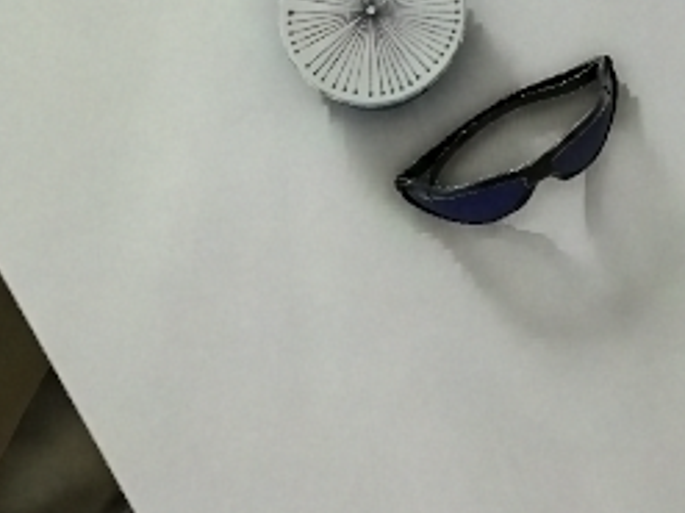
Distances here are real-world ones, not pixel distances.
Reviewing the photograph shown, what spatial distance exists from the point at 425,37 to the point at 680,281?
19.5cm

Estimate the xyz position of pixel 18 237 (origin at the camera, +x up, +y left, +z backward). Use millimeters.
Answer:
(11, 188, -1105)

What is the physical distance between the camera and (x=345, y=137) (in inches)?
43.09

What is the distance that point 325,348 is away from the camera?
1079mm

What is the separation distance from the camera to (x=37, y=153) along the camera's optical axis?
1.111 m

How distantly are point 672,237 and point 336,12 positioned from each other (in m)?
0.224

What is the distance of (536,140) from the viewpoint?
1084mm

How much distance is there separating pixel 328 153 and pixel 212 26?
102 mm

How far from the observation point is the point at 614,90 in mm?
1076

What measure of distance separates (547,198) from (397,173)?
85 mm

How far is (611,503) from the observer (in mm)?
1052

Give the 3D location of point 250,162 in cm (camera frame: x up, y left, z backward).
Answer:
(5.4, 5.2, -109.8)

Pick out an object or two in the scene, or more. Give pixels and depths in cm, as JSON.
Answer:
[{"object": "dark sunglasses", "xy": [495, 195], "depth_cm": 105.1}, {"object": "round container", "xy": [397, 6], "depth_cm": 106.8}]

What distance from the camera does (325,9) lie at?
1.071 m

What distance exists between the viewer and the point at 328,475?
3.507 ft
